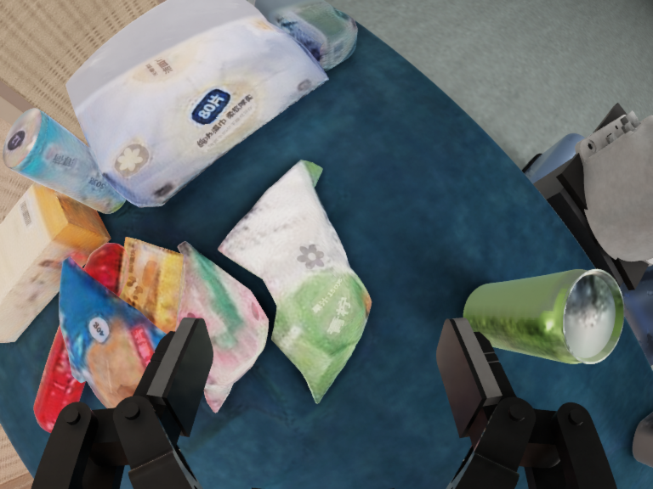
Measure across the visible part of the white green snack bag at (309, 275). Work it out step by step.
Physical size ≈ 14.9 cm
Opposite edges: (261, 195), (353, 349)
Apparent size = √((353 - 261)² + (349 - 195)²) = 179 px
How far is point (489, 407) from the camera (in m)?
0.08
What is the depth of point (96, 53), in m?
0.28
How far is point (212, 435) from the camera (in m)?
0.27
